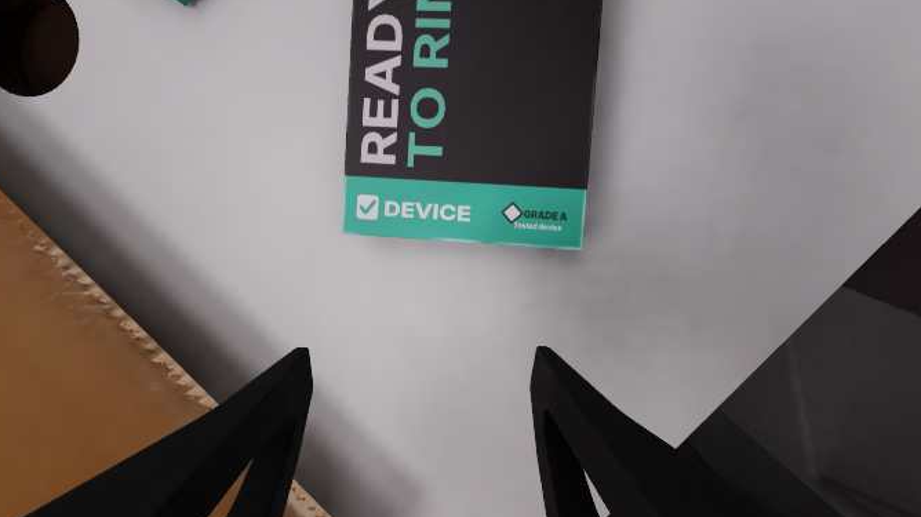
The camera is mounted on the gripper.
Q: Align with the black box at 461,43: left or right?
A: right
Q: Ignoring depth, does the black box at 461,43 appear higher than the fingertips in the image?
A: yes
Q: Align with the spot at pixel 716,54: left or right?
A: right
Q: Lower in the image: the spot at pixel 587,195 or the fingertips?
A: the fingertips
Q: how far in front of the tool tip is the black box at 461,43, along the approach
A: 121 millimetres
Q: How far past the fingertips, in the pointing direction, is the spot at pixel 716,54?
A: 148 millimetres
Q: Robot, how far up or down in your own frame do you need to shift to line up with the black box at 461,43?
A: 65 millimetres up
